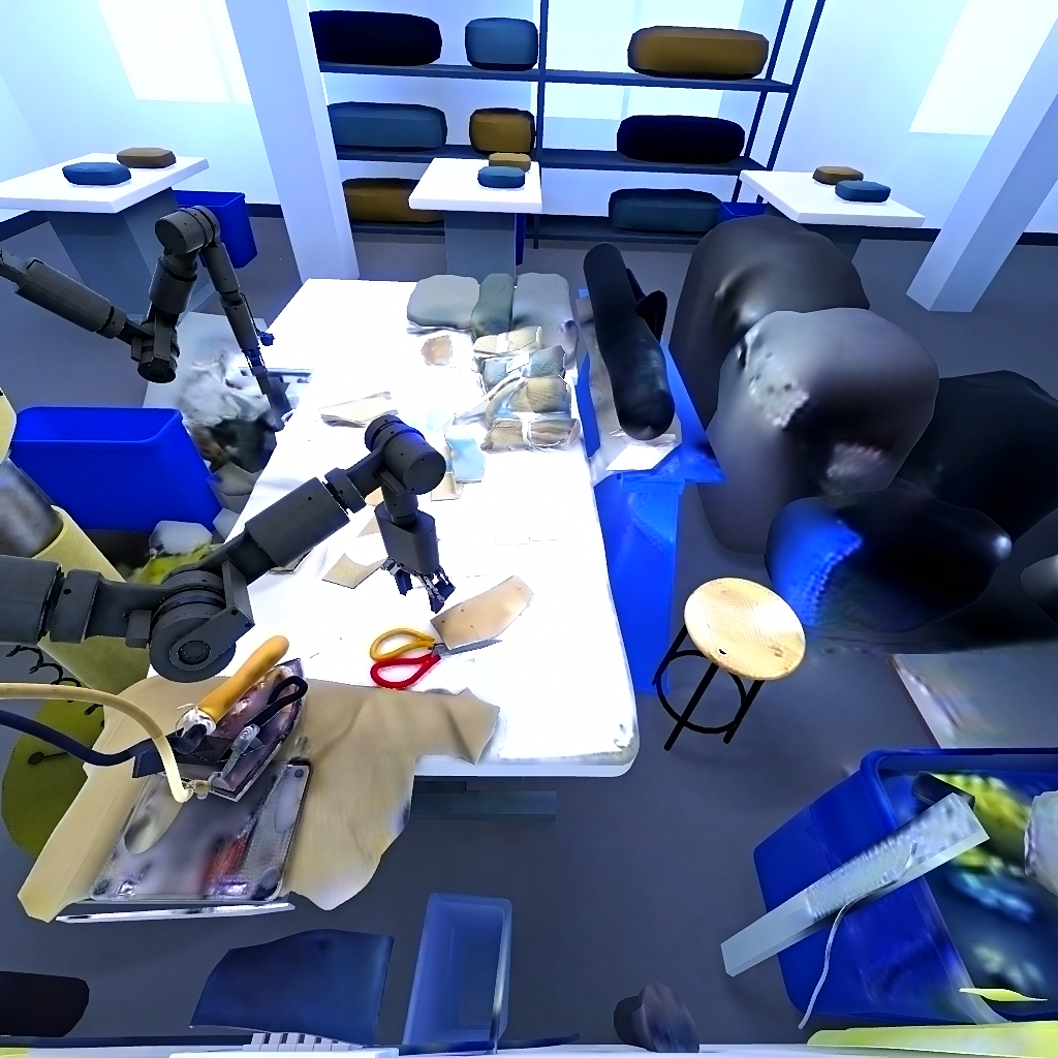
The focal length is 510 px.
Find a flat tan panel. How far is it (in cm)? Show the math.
Location: (486, 622)
Opposite edges: (441, 638), (532, 591)
Span in pixels = sqrt((532 - 441)^2 + (638 - 591)^2) = 102 px
Real span: about 18.9 cm
Distance from the camera = focal length * real span / span in pixels = 510 * 18.9 / 102 = 94.5 cm
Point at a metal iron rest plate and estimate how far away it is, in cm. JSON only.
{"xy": [209, 831], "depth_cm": 66.0}
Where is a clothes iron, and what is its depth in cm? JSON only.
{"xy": [261, 694], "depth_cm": 73.7}
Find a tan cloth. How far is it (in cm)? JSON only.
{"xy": [367, 744], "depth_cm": 73.9}
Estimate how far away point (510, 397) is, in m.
1.27
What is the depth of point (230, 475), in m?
1.96
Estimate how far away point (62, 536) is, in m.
0.79
